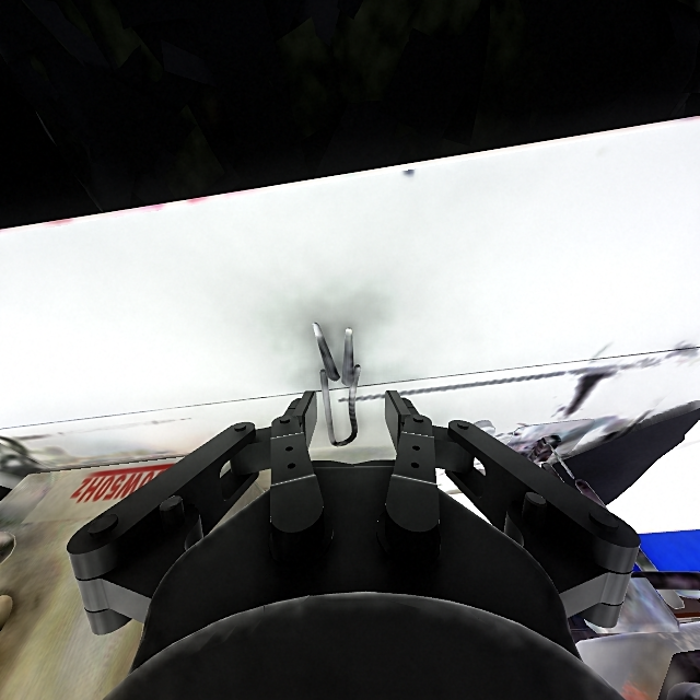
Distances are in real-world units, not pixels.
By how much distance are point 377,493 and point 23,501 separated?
317mm

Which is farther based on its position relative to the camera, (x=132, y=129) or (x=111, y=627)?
(x=132, y=129)

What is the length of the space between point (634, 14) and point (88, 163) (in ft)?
2.736

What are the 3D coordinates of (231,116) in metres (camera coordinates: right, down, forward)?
(-0.163, -0.321, 0.318)

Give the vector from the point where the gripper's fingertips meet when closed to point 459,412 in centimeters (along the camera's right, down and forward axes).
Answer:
(9.1, 1.5, 4.3)

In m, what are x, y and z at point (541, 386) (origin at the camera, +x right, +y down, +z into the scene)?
(0.146, 0.028, 0.176)

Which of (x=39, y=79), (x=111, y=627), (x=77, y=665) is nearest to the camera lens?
(x=111, y=627)

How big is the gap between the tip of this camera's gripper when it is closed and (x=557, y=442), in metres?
0.210

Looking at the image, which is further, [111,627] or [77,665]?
[77,665]

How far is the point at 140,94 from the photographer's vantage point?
30.7 cm

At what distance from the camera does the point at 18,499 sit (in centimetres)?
19.4

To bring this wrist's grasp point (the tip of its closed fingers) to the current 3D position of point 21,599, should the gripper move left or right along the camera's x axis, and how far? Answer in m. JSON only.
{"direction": "left", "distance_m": 0.202}

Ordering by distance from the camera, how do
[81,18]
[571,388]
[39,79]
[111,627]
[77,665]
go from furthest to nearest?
[39,79] > [81,18] > [571,388] > [77,665] > [111,627]

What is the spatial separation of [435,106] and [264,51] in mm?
222

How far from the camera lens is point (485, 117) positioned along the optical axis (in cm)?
30.1

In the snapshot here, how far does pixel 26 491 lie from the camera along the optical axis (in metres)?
0.198

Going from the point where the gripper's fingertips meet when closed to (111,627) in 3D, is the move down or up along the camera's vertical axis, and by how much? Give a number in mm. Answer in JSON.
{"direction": "down", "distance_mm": 30}

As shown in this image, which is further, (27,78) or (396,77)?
(27,78)

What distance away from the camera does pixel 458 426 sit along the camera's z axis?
10.1cm

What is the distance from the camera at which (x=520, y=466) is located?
77 mm

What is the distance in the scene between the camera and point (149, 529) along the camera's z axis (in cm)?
6.1

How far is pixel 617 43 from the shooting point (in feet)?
0.927

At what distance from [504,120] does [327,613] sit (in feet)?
1.585

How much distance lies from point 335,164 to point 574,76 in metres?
0.312

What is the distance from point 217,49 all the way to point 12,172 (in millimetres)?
517

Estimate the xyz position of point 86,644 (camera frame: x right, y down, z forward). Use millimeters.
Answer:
(-139, 156, 122)

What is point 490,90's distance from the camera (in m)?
0.286
